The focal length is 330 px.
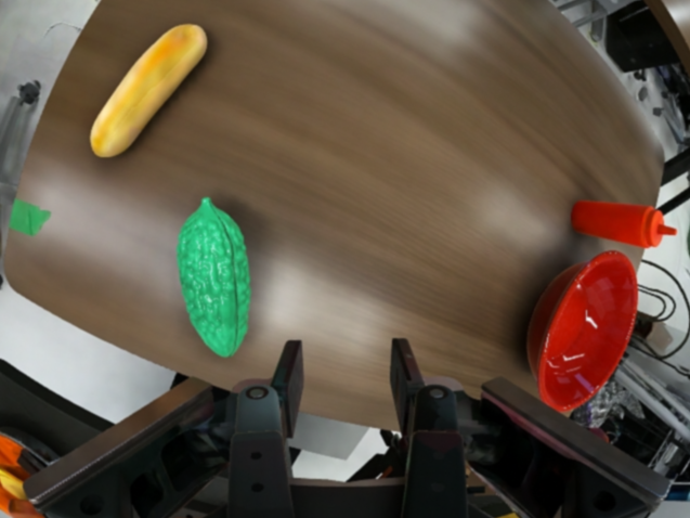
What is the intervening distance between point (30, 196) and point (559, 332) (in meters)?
0.480

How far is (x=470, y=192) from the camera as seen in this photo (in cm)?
23.9

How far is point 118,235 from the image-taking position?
0.613 feet

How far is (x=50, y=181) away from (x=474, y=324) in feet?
1.147

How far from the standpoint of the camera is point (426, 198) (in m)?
0.231

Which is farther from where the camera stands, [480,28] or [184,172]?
[480,28]

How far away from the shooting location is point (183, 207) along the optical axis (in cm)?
19.5

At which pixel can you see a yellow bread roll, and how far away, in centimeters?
(155,78), 15.4 centimeters

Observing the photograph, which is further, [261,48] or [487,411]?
[261,48]

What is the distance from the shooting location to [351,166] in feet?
0.704

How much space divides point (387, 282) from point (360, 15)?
0.195m

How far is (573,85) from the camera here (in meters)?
0.245

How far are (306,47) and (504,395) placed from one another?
222mm

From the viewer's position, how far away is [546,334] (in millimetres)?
220

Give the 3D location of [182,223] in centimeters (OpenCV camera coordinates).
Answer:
(-10.5, -2.3, 19.7)

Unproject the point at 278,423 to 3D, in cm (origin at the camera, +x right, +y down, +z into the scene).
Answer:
(-1.7, 4.1, 7.6)

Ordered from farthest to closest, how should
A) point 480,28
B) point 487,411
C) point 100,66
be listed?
1. point 480,28
2. point 100,66
3. point 487,411

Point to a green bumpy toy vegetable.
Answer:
[217,249]

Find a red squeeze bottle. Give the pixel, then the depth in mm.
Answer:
[640, 230], 190 mm

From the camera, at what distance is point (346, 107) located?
20.6cm
